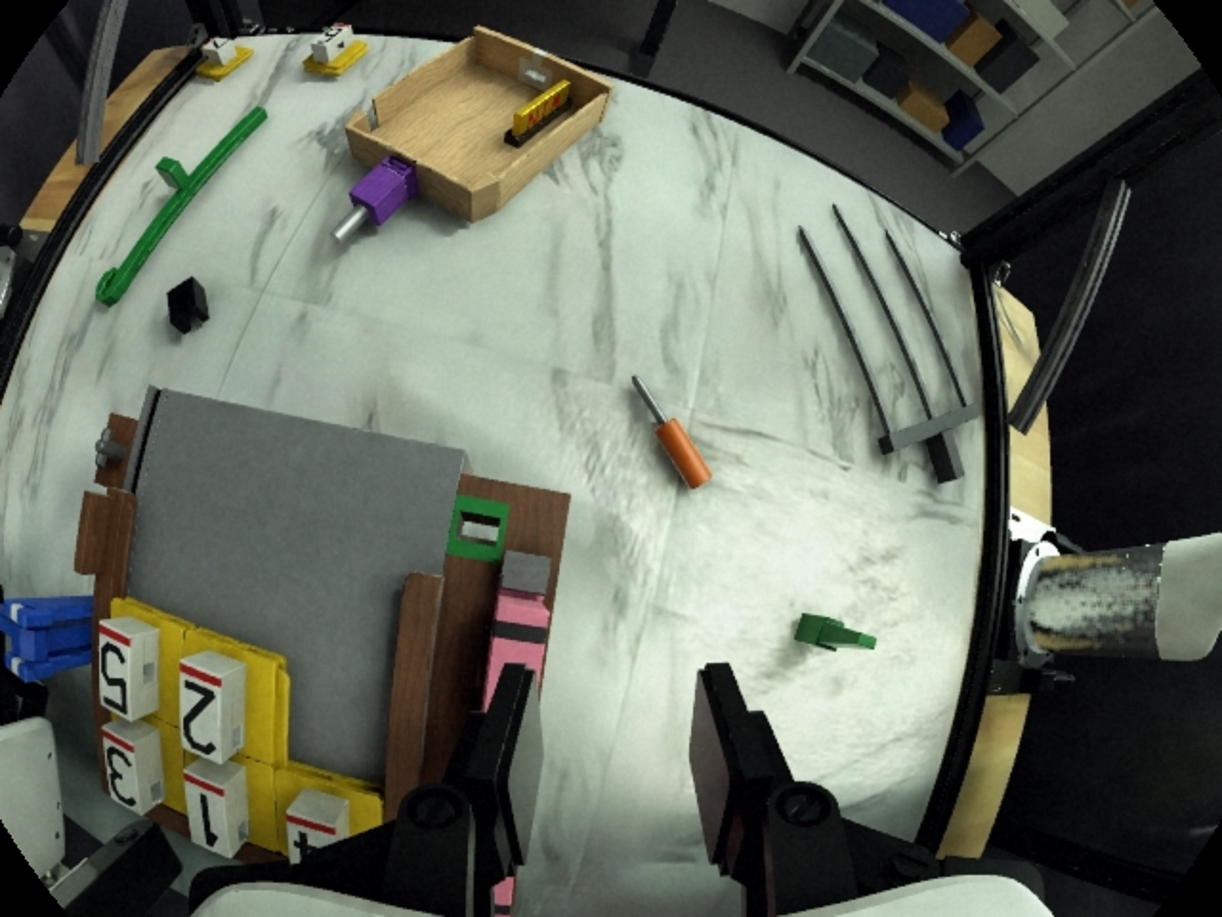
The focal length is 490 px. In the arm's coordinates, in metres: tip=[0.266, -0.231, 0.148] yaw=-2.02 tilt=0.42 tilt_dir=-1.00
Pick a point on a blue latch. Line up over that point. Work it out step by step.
Blue latch: at (84, 627)
Spot straight below the gripper: (547, 619)
Error right in the picture: about -0.232 m
Error up in the picture: about -0.013 m
Picture right, in the arm's axes = (cos(yaw), sin(yaw)) = (cos(-2.02), sin(-2.02)) = (-0.434, -0.901)
Picture up, in the arm's axes = (-sin(yaw), cos(yaw)) = (0.901, -0.434)
Move = error right * picture right + error up * picture up = -0.232 * (-0.434, -0.901) + (-0.013) * (0.901, -0.434) = (0.089, 0.215) m
Goal = tip + move = (0.266, -0.231) + (0.089, 0.215) = (0.355, -0.016) m
Length of the move = sqrt(0.089^2 + 0.215^2) = 0.233 m
Lined up before the move (within 0.02 m)? 0.233 >= 0.02, so no
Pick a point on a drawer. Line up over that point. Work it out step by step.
Drawer: at (438, 123)
Spot straight below the gripper: (547, 619)
Error right in the picture: about -0.105 m
Error up in the picture: about 0.359 m
Picture right, in the arm's axes = (cos(yaw), sin(yaw)) = (cos(-2.02), sin(-2.02)) = (-0.434, -0.901)
Picture up, in the arm's axes = (-sin(yaw), cos(yaw)) = (0.901, -0.434)
Move = error right * picture right + error up * picture up = -0.105 * (-0.434, -0.901) + 0.359 * (0.901, -0.434) = (0.369, -0.061) m
Goal = tip + move = (0.266, -0.231) + (0.369, -0.061) = (0.635, -0.292) m
Length of the move = sqrt(0.369^2 + (-0.061)^2) = 0.374 m
Lined up before the move (within 0.02 m)? 0.374 >= 0.02, so no
